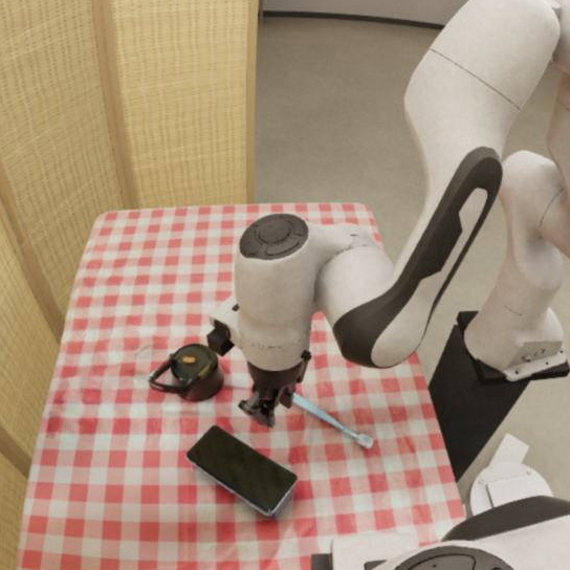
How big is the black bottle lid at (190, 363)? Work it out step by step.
Actual span ≈ 9.9 cm
Opposite edges: (180, 398), (197, 343)
Span in pixels = √((197 − 180)² + (398 − 343)²) = 58 px
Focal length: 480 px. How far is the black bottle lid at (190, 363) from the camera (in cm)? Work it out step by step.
Distance = focal length × actual span ÷ span in pixels = 480 × 9.9 ÷ 58 = 81.9 cm
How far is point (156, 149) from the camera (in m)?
1.558
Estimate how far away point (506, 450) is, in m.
1.582
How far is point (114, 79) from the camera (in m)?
1.292
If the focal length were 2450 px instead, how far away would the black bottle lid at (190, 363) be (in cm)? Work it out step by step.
Distance = focal length × actual span ÷ span in pixels = 2450 × 9.9 ÷ 58 = 418.2 cm
